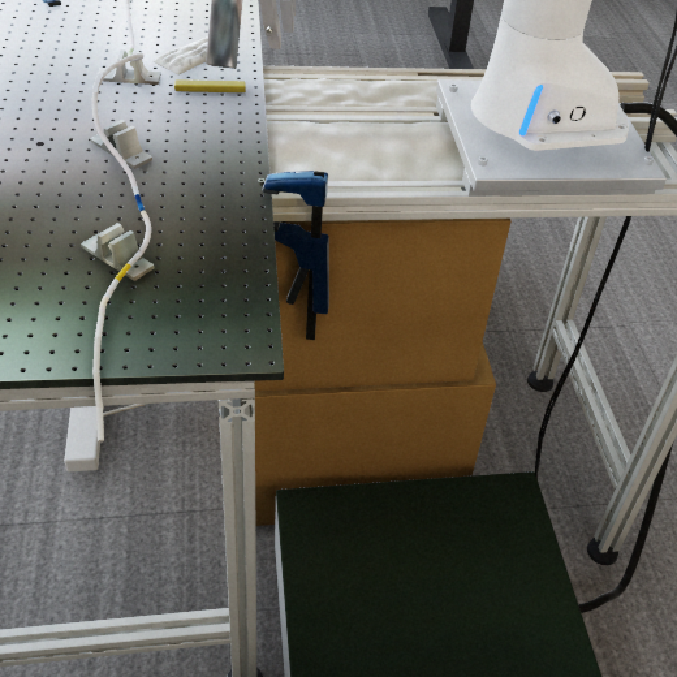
Q1. How far do you reckon the white cable at (x=137, y=257) is from the blue bar clamp at (x=306, y=250)? Round it.
A1. 0.3 meters

Q2. How far do you reckon point (x=264, y=61) is from point (x=668, y=624)? Round it.
A2. 2.2 meters

Q3. How far do you reckon point (x=195, y=234) is from point (x=335, y=324)? Round it.
A3. 0.4 meters

Q4. How far do you reckon point (x=263, y=311) is from point (x=388, y=202)? Round it.
A4. 0.3 meters

Q5. How far does the camera sit from the blue bar clamp at (x=306, y=250)? Round it.
A5. That's 1.3 meters.

Q6. Tell which is farther away: the white cable at (x=137, y=257) or point (x=264, y=61).
A6. The more distant is point (x=264, y=61).

Q7. How far does the camera sit from point (x=388, y=202)? Round it.
A7. 1.2 meters from the camera.

